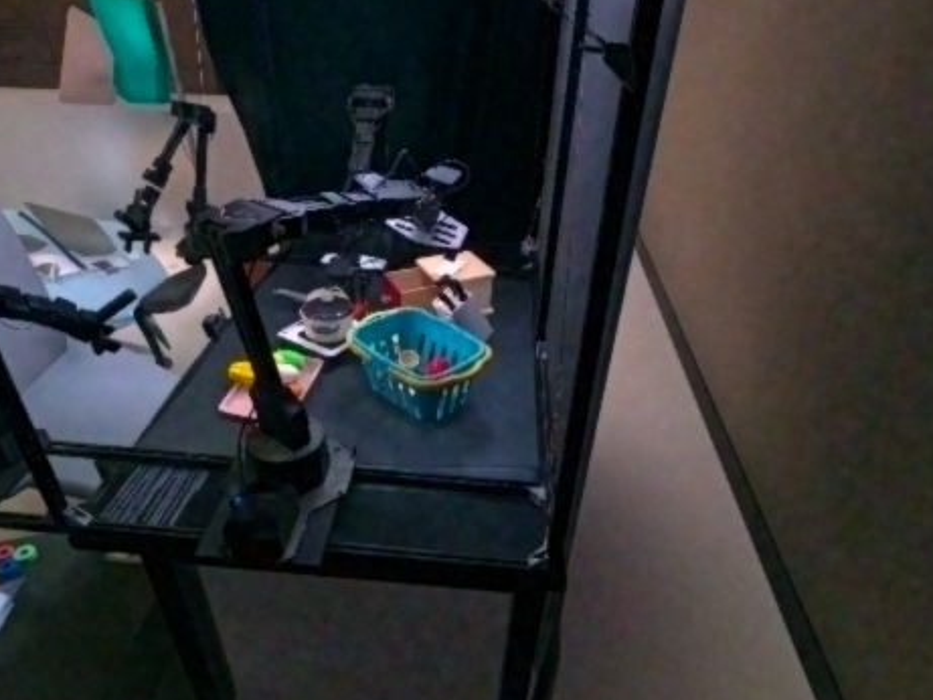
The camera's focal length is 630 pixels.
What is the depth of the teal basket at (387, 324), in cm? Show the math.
Physical size ~ 26.1 cm
Opposite edges: (356, 325), (469, 391)
Size in the image = sqrt((469 - 356)**2 + (391 - 325)**2) = 131 px
Distance from the camera = focal length * physical size / size in the image = 630 * 26.1 / 131 = 125.5 cm
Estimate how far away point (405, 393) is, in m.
1.190
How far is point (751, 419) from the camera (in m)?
2.066
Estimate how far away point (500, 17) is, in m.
1.558
